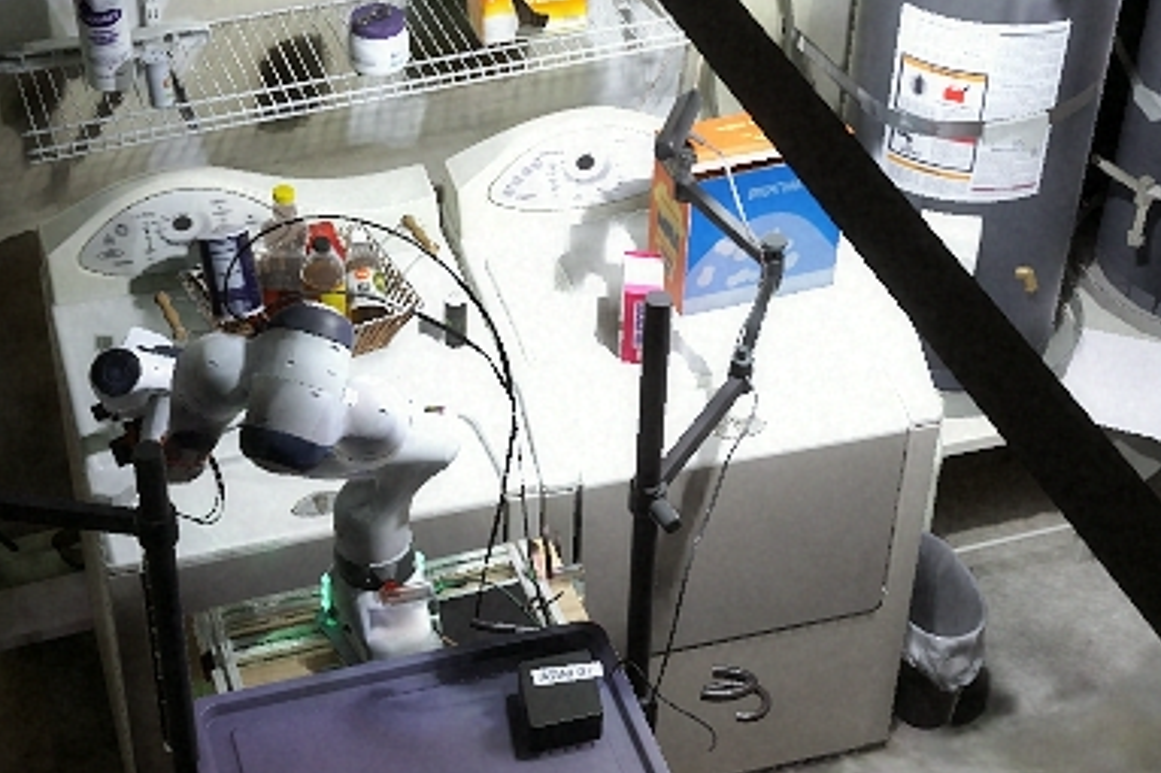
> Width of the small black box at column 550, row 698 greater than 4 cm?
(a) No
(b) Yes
b
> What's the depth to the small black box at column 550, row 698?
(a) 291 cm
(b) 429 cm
a
